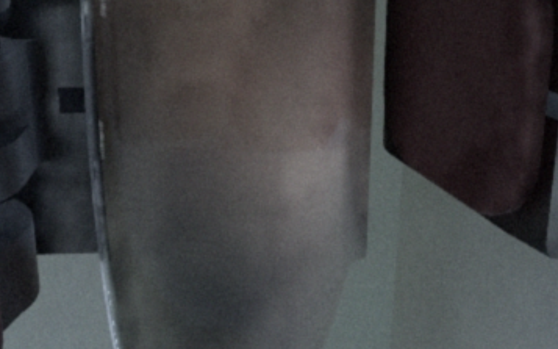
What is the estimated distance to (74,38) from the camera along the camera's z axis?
3.96 inches

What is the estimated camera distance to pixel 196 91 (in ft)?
0.322

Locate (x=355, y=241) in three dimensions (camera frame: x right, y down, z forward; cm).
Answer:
(1.1, 1.0, 14.6)

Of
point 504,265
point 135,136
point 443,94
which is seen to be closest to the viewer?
point 135,136

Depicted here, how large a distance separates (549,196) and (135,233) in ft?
0.138

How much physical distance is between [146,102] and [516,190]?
0.039 m

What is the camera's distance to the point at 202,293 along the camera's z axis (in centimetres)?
10.7

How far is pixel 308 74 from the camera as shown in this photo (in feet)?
0.367

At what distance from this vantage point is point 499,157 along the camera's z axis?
108 mm

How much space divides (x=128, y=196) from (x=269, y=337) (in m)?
0.034

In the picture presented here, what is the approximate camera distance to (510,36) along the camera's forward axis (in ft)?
0.339

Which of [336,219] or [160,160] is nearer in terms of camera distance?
[160,160]

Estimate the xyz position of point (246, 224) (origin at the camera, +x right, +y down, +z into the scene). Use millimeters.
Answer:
(-3, 5, 109)

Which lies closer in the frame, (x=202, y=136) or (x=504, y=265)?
(x=202, y=136)

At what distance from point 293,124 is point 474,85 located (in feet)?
0.066

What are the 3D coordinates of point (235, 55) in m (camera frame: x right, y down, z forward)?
(-0.004, -0.011, 0.101)

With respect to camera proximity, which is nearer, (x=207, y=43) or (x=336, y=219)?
(x=207, y=43)

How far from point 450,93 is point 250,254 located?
2.9 cm

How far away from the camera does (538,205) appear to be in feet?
0.350

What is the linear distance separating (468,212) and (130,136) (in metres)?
0.178

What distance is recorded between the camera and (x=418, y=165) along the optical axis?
12.5 centimetres

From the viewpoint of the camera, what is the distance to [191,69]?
0.097 meters

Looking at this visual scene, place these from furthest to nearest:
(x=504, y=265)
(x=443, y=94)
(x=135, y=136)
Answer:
(x=504, y=265) → (x=443, y=94) → (x=135, y=136)
